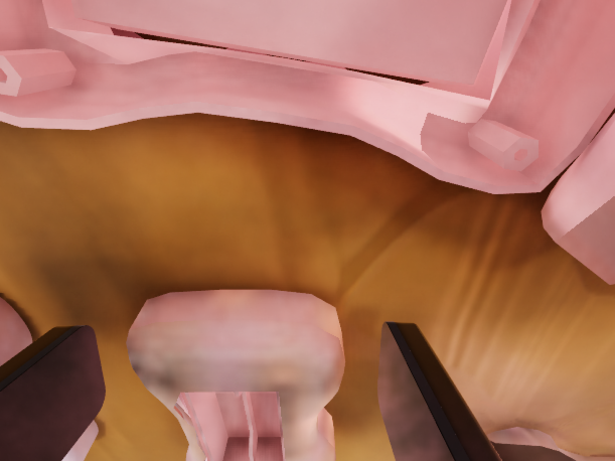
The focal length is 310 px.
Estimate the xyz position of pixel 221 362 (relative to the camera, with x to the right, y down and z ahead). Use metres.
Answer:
(-0.019, 0.029, 0.067)

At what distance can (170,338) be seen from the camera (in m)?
0.07

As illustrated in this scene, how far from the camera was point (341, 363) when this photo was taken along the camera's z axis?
0.244ft

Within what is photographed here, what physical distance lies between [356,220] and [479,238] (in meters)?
0.03

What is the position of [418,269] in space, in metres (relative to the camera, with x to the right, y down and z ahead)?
(0.027, 0.010, 0.076)

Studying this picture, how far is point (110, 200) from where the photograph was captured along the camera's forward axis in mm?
65

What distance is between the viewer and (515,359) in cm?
9.6

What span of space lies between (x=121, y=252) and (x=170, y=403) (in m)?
0.04

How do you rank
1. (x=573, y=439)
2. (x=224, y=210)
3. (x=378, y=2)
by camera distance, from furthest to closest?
(x=573, y=439) → (x=224, y=210) → (x=378, y=2)

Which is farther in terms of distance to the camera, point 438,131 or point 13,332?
point 13,332

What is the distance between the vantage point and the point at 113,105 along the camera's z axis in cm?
4.8

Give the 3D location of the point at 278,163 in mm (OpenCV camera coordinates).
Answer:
(-6, -13, 61)

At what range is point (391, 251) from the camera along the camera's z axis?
0.07 m

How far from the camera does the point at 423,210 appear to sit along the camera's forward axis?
6.8 cm

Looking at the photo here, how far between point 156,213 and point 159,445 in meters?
0.11

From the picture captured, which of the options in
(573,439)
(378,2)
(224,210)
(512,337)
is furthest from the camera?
(573,439)

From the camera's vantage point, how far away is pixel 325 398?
0.249ft

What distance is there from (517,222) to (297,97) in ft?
0.18

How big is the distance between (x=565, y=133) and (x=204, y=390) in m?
0.08

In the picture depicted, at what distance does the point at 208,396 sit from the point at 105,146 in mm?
72

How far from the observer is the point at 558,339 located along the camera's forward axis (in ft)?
0.30

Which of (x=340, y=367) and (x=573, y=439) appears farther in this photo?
(x=573, y=439)
